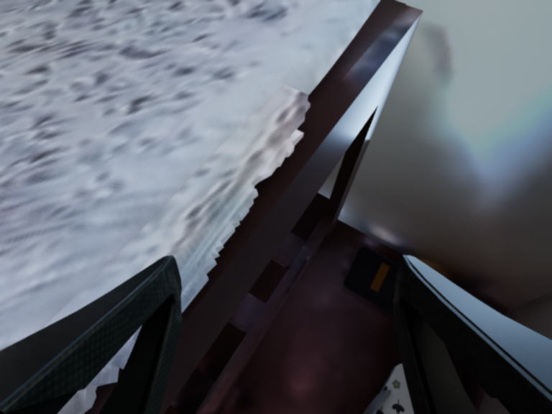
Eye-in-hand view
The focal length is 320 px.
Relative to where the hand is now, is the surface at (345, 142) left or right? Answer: Pretty sure it's right.
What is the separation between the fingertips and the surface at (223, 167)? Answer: Close to 0.085m.
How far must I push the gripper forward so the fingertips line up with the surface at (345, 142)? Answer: About 0.198m.
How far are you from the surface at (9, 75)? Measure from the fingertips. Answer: approx 0.216m
